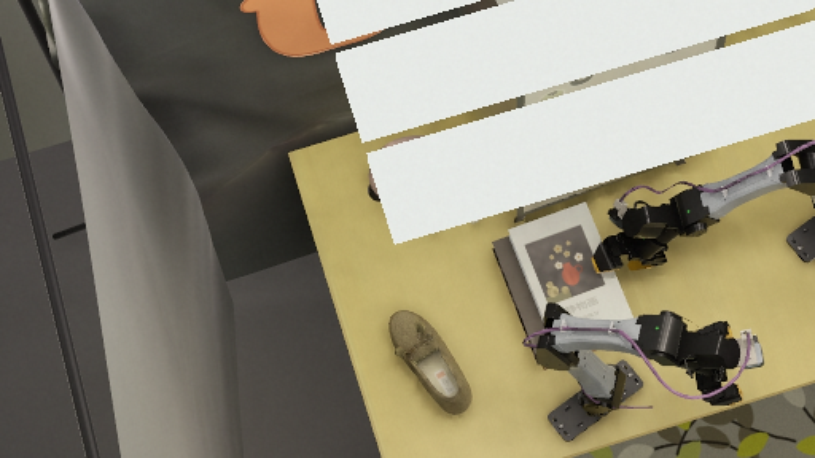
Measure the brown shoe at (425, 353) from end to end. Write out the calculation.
Physical size: about 24.6 cm
Edge pixels: (392, 314), (469, 405)
Apparent size = sqrt((469 - 392)^2 + (405 - 314)^2) = 119 px
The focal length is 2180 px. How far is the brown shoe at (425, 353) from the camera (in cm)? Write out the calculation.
Distance = focal length * physical size / apparent size = 2180 * 24.6 / 119 = 450.7 cm
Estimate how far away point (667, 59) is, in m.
3.910
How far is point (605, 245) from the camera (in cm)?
431.6
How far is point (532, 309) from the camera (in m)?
4.381
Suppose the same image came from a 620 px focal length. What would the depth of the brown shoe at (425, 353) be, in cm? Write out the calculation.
Distance = focal length * physical size / apparent size = 620 * 24.6 / 119 = 128.2 cm
